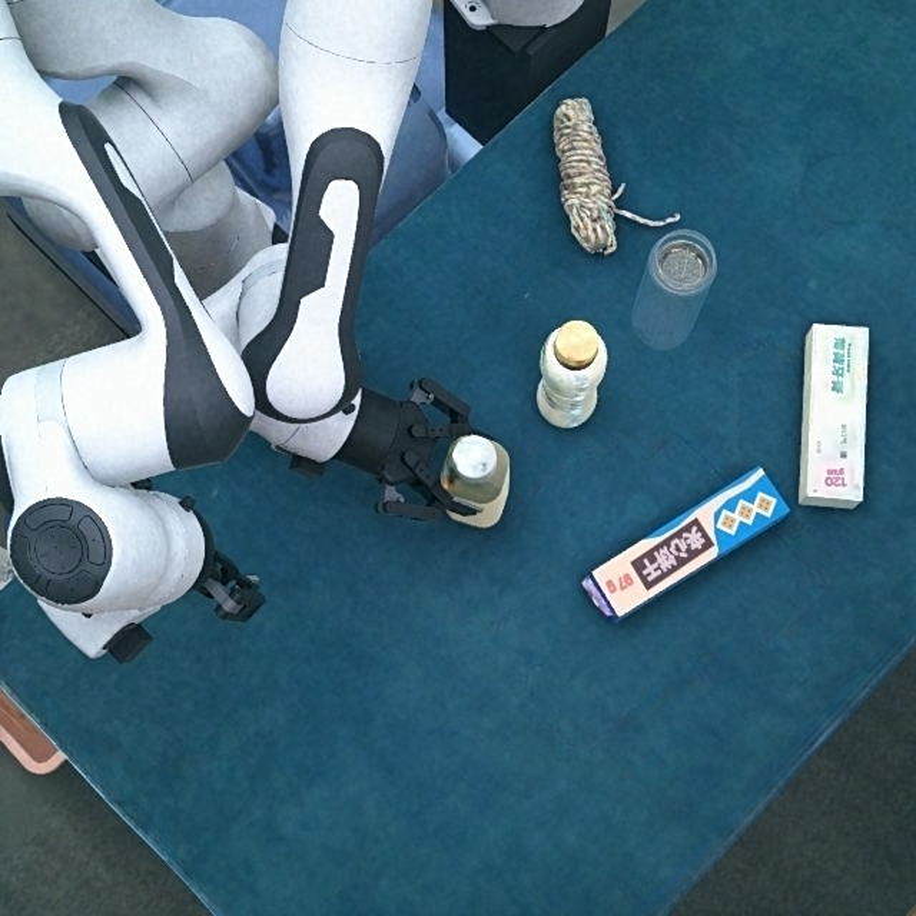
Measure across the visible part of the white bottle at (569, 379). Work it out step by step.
Actual size: about 5.4 cm
Edges: (542, 374), (596, 385)
Size in the image = sqrt((596 - 542)^2 + (385 - 374)^2) = 55 px
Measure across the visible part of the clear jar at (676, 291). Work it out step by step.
Actual size: about 6.7 cm
Edges: (642, 276), (703, 303)
Size in the image = sqrt((703 - 642)^2 + (303 - 276)^2) = 67 px
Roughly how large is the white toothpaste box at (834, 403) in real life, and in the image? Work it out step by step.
Actual size: about 19.1 cm
Edges: (830, 506), (838, 326)
Size in the image = sqrt((838 - 830)^2 + (506 - 326)^2) = 180 px
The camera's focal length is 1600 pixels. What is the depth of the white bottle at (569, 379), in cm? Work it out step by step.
Depth = focal length * actual size / size in the image = 1600 * 5.4 / 55 = 157.1 cm
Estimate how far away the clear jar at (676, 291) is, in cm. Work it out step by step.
Depth = focal length * actual size / size in the image = 1600 * 6.7 / 67 = 160.0 cm
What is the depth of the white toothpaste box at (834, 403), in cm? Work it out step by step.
Depth = focal length * actual size / size in the image = 1600 * 19.1 / 180 = 169.8 cm
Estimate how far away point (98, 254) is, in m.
1.727
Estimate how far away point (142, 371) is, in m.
1.065
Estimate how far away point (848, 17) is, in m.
1.810
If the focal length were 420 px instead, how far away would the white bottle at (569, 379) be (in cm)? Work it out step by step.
Depth = focal length * actual size / size in the image = 420 * 5.4 / 55 = 41.2 cm
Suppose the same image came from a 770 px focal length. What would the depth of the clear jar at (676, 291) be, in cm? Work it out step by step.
Depth = focal length * actual size / size in the image = 770 * 6.7 / 67 = 77.0 cm
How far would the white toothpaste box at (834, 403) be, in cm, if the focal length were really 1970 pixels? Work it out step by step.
Depth = focal length * actual size / size in the image = 1970 * 19.1 / 180 = 209.0 cm
